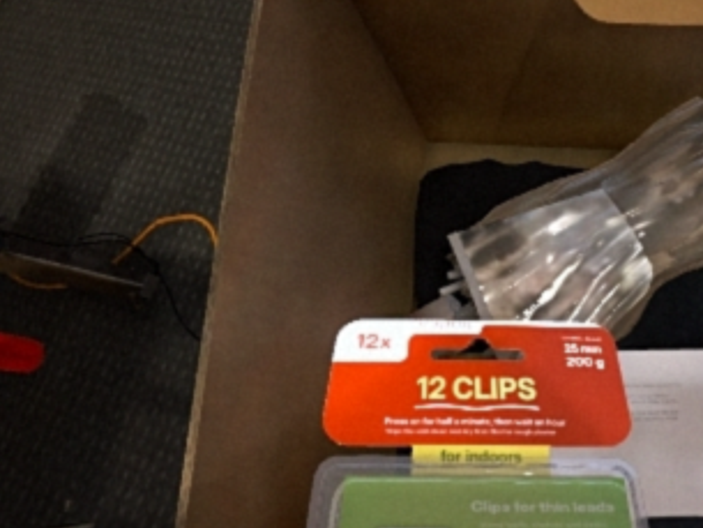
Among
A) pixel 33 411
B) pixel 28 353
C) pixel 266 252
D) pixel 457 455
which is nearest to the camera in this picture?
pixel 457 455

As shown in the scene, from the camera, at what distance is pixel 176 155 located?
127.8cm

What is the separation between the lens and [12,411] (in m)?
1.267

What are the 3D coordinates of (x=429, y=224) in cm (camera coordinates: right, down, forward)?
(6.2, -2.8, 38.9)

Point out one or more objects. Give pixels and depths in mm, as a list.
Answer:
- clear crinkled cylinder [648, 234]: 273 mm

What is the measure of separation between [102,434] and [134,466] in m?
0.100

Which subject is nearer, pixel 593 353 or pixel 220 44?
pixel 593 353

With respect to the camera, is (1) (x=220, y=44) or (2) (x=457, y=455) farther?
(1) (x=220, y=44)

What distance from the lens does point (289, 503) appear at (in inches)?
9.28

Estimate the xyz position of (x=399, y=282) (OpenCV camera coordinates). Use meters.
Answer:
(0.039, 0.013, 0.380)

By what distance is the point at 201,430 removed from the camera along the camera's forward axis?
0.178m

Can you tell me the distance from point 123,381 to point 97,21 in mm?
914

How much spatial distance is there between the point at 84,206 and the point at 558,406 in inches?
52.85

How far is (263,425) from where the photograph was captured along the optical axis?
21.2 centimetres

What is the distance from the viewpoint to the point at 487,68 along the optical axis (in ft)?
0.990

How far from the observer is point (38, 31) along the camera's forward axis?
1.608 metres

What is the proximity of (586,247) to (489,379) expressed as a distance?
13.2 centimetres

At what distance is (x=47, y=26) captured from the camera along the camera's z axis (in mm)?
1598
